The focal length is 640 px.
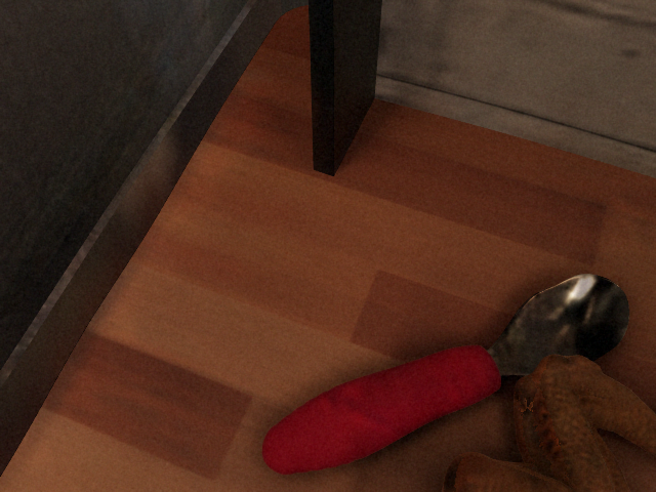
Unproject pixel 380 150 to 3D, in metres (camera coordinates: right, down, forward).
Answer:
(0.022, -0.039, 0.260)

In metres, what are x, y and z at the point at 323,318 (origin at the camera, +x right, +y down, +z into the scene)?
(-0.002, 0.025, 0.225)

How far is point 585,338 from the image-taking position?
217 millimetres

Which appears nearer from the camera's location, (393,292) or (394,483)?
(394,483)

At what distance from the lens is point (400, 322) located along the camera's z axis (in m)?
0.224

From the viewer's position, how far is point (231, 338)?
8.71 inches

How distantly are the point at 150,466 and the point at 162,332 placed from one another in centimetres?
4.5

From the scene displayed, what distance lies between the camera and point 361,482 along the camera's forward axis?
0.198m

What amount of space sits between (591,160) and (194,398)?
17.9cm

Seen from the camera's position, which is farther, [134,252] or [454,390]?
[134,252]

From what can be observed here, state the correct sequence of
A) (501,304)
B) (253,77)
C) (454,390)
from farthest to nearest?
(253,77) > (501,304) > (454,390)

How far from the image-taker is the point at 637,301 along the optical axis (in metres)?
0.227

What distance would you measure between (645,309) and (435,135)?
103 mm

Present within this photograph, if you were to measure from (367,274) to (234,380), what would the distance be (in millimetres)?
61

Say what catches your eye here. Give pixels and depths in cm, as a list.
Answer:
- red handled utensil (340, 439): 19.1 cm

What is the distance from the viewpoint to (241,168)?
25.6cm

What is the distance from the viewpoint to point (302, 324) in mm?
224

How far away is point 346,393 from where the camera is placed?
0.648 ft
